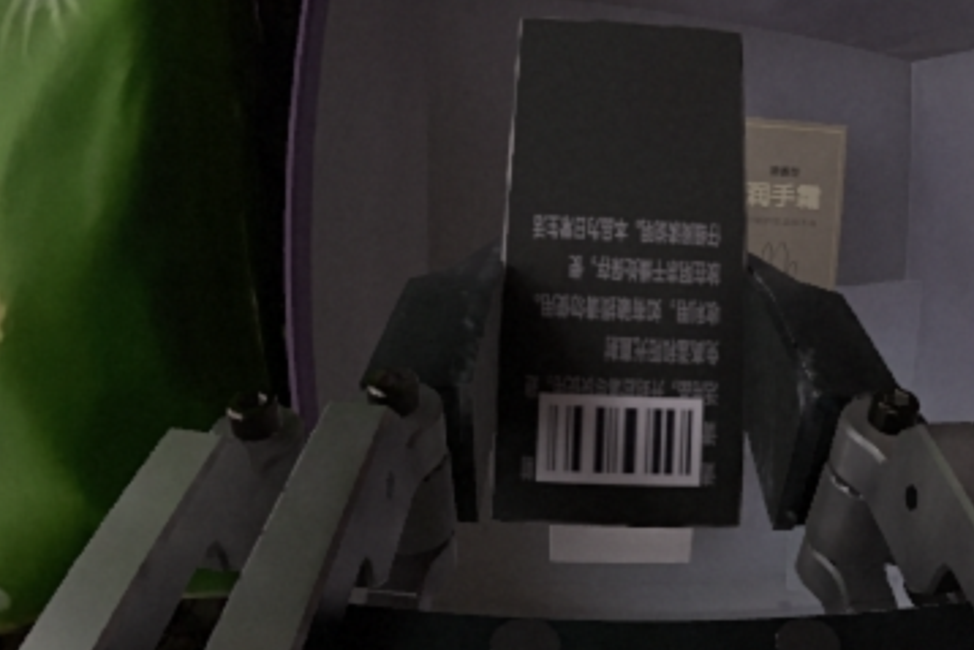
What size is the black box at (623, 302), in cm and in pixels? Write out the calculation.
Real size ≈ 7.9 cm
Opposite edges: (614, 527), (636, 21)
Size in the image = √((636 − 614)² + (527 − 21)²) = 506 px
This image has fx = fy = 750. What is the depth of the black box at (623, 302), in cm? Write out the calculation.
Depth = focal length × real size / size in the image = 750 × 7.9 / 506 = 11.7 cm
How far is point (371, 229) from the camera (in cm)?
24.4
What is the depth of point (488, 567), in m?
0.351
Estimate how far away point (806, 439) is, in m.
0.081
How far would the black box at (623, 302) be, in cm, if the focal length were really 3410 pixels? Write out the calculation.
Depth = focal length × real size / size in the image = 3410 × 7.9 / 506 = 53.2 cm
